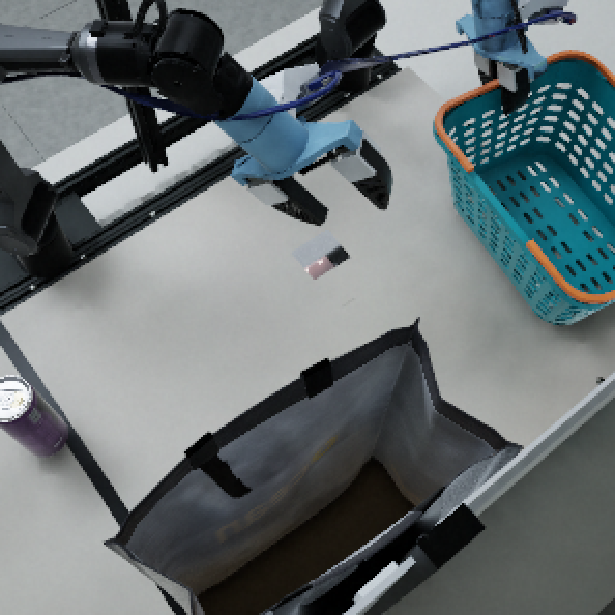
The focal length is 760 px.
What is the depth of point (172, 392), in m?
1.02
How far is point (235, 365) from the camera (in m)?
1.03
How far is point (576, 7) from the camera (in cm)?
150.9
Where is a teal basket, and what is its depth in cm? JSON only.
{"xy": [475, 183], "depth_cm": 97.2}
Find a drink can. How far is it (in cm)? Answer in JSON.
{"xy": [36, 435], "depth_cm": 90.0}
